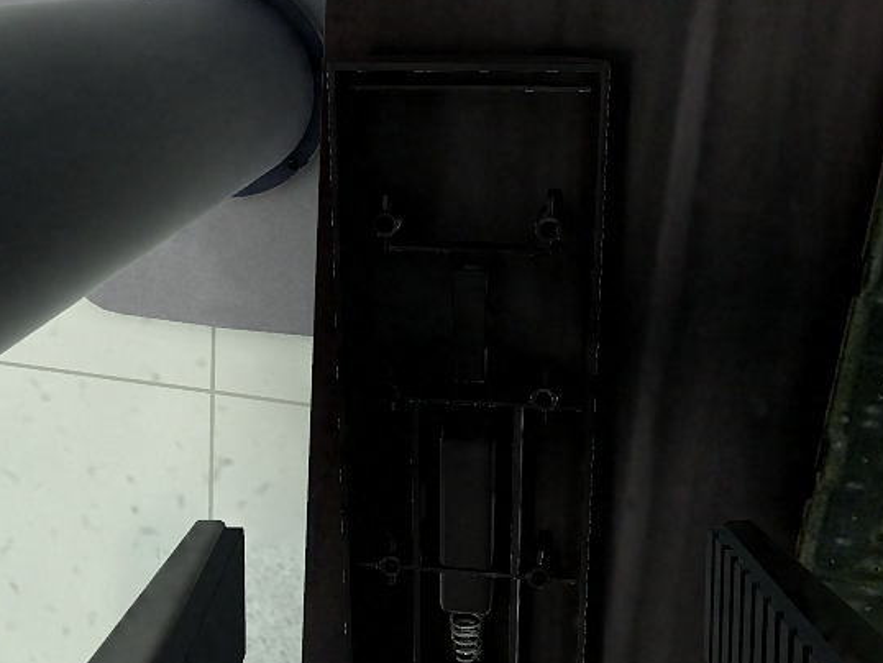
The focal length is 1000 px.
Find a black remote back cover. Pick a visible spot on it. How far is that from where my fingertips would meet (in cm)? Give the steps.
Where the fingertips would meet: pixel (470, 563), depth ≈ 16.0 cm
Black remote back cover: pixel (475, 557), depth ≈ 18.3 cm
Ahead = object depth - fingertip depth = 18.3 - 16.0 = 2.3 cm
Right of the fingertips ≈ 0.2 cm
Down from the fingertips ≈ 0.6 cm
Total distance = √(ahead² + right² + down²) = √(2.3² + 0.2² + 0.6²) = 2.4 cm
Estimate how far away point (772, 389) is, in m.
0.178
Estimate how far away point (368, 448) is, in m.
0.183
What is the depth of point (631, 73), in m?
0.167
